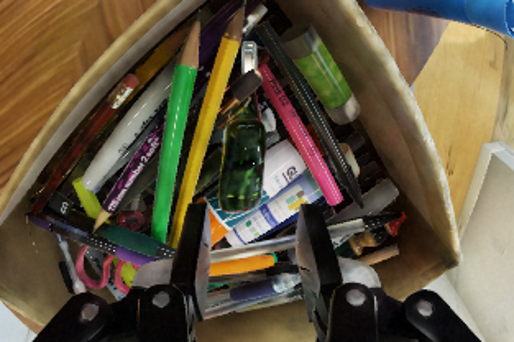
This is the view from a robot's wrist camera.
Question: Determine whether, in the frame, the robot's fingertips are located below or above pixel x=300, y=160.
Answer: below

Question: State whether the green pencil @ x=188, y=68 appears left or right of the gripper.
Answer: left

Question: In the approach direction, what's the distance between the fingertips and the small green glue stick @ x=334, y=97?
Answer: 2.5 inches

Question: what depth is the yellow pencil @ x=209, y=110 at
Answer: 4.9 inches

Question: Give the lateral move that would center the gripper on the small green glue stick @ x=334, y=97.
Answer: right: 1.7 inches

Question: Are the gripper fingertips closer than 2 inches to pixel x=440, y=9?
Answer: no

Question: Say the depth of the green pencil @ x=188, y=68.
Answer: 4.5 inches

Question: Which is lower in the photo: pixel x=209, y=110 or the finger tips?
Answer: the finger tips

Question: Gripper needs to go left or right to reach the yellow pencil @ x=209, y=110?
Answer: left

